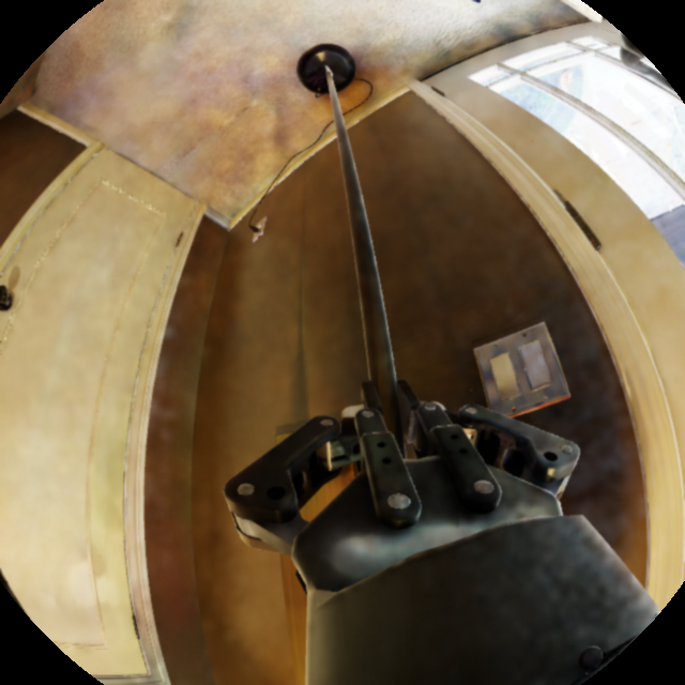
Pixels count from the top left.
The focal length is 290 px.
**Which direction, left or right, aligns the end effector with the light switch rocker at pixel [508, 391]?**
Right

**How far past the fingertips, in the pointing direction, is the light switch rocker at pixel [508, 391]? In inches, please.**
5.8 inches

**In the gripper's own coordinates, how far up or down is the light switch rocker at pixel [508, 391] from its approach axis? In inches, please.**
3.1 inches down

